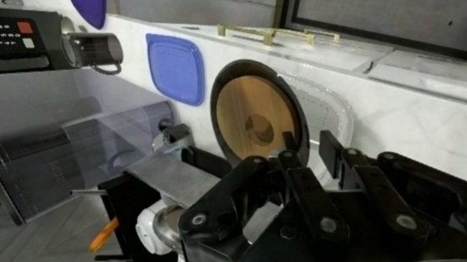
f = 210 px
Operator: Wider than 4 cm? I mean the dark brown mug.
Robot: yes
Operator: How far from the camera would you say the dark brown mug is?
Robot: 41.9 cm
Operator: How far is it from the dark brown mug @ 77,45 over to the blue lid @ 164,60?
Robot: 18.7 cm
